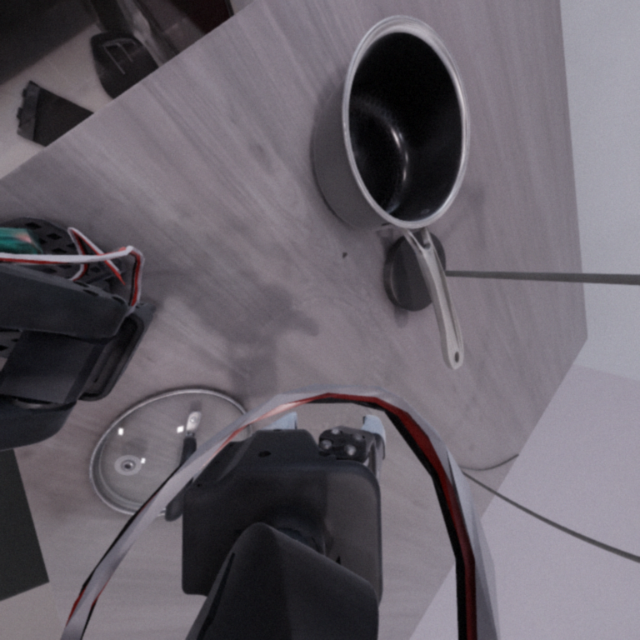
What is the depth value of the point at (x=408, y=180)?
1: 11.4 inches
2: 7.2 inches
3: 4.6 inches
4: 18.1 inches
1
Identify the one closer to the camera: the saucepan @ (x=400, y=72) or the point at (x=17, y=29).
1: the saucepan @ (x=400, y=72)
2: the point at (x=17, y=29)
1
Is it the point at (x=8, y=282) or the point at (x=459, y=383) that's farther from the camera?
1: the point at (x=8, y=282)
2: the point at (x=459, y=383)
2
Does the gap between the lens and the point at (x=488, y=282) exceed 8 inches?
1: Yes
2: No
1
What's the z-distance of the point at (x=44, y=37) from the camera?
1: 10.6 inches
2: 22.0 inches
2
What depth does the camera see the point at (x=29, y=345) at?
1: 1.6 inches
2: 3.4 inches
2
